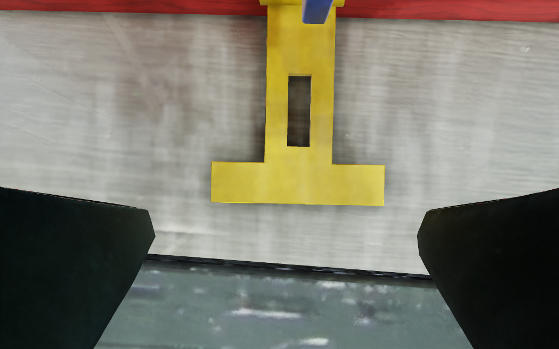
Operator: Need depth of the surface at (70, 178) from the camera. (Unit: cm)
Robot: 14.8cm
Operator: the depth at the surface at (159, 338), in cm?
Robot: 15.1cm
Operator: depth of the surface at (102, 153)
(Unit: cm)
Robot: 14.7cm
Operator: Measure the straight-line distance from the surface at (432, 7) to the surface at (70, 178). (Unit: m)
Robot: 0.184m
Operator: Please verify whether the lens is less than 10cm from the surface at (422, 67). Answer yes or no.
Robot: no
